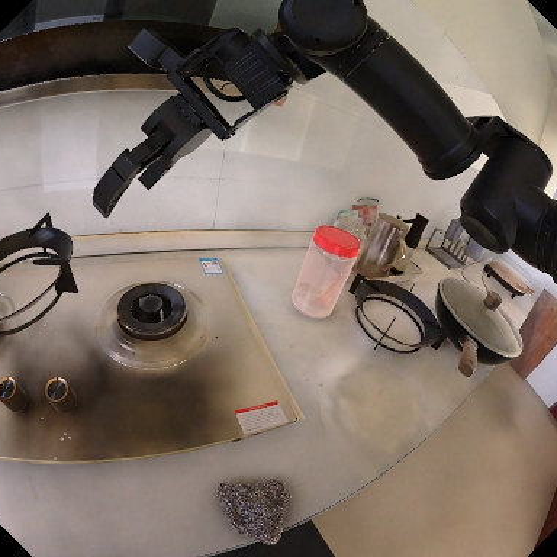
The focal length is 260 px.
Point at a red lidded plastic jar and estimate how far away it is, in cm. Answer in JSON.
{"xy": [315, 302], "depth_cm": 52.6}
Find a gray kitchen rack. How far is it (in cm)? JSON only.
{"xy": [454, 225], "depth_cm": 99.8}
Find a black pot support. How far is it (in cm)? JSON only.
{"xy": [58, 237], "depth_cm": 33.2}
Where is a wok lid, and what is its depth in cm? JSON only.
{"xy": [491, 316], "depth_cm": 49.7}
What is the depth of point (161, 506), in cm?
19.4
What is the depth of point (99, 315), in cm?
37.9
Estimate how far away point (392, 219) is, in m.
0.676
